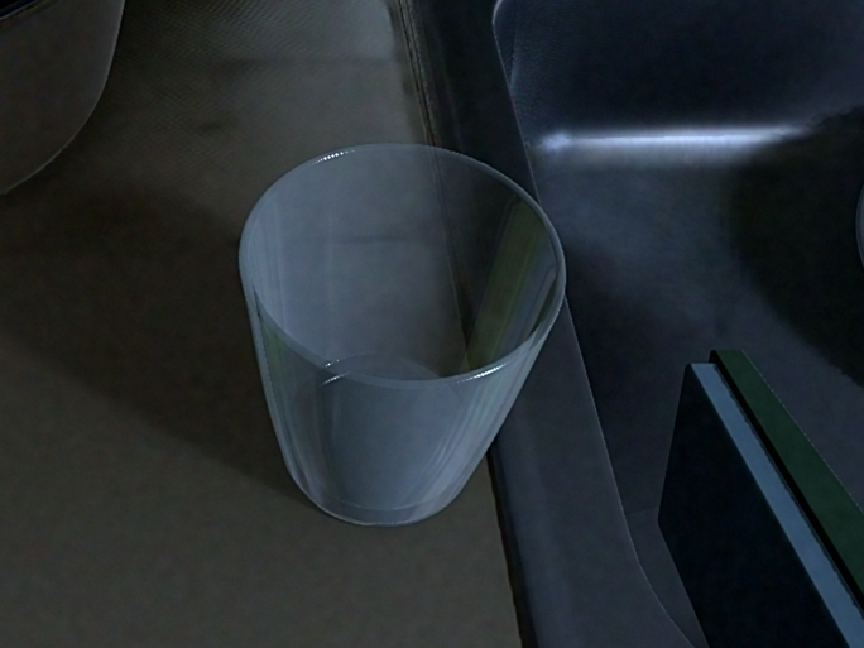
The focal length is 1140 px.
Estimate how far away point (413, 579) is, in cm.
32.1
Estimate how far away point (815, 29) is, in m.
0.58
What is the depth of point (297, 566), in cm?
32.3
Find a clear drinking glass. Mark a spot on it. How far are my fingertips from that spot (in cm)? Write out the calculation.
Where the fingertips would meet: at (293, 443), depth: about 12.9 cm
Clear drinking glass: at (426, 265), depth: about 33.6 cm
Forward = object depth - fingertip depth = 33.6 - 12.9 = 20.7 cm
Right of the fingertips: about 3.8 cm
Down from the fingertips: about -1.7 cm
Total distance = sqrt(forward^2 + right^2 + down^2) = sqrt(20.7^2 + 3.8^2 + (-1.7)^2) = 21.1 cm
